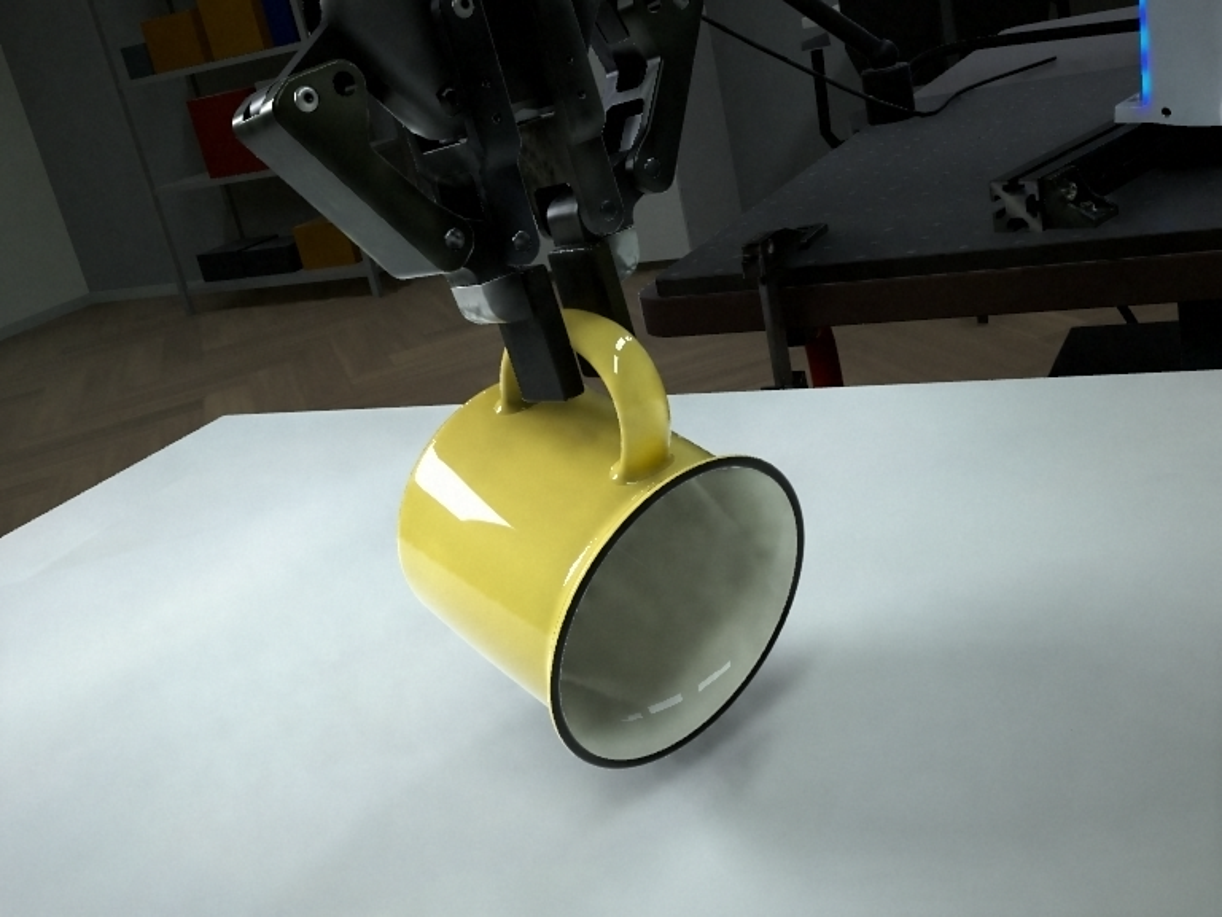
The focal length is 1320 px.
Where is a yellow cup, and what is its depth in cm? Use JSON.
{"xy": [549, 542], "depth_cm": 34.7}
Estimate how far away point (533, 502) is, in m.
0.35
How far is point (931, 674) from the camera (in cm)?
41.7
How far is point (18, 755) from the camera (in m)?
0.51
